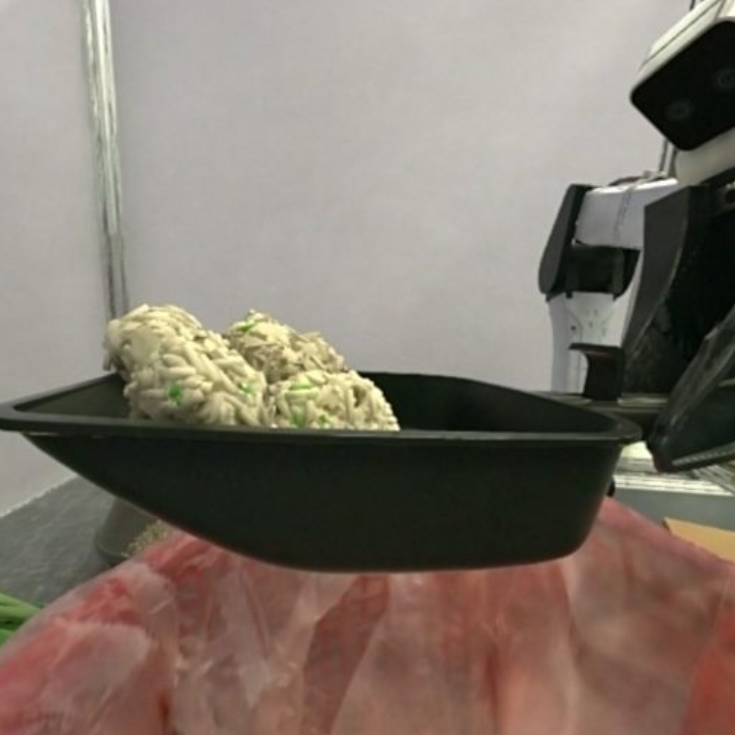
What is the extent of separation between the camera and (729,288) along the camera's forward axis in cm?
15.8

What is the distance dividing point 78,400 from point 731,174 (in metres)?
0.230

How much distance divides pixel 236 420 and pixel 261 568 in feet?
0.426

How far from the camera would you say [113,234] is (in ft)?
2.477

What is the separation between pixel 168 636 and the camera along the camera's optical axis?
13.1 centimetres

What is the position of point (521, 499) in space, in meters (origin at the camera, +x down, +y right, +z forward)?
(0.024, 0.027, 0.065)

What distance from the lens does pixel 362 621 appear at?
182 mm

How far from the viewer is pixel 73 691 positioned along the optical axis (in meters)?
0.101

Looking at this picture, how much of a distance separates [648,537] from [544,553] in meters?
0.137

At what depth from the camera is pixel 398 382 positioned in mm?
159

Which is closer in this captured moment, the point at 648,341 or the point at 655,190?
the point at 648,341

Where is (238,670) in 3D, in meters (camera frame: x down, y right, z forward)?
(0.122, -0.051, 0.151)

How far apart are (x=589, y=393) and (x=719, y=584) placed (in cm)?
9.6

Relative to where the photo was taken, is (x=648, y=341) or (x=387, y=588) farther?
(x=387, y=588)

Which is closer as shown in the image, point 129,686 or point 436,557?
point 436,557

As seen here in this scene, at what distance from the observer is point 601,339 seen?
1.444ft

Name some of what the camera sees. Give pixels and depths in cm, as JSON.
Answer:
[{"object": "black litter scoop", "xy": [302, 499], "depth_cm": 5.8}]

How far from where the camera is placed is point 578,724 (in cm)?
15.6
